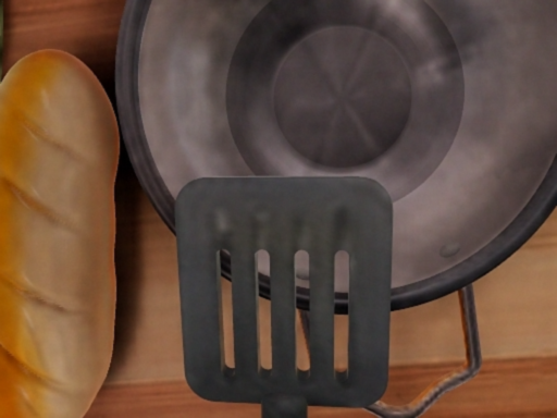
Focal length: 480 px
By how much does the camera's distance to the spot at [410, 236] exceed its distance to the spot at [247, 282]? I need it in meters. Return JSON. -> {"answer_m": 0.041}
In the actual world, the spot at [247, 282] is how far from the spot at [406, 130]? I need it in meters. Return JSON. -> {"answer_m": 0.071}
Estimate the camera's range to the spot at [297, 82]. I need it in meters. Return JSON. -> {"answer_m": 0.127}
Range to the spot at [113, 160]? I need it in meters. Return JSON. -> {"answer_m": 0.125}
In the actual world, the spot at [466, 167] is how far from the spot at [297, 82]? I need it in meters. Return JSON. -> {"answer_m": 0.049}
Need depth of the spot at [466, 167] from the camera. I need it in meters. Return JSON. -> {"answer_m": 0.118}
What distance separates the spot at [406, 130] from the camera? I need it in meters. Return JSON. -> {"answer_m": 0.126}
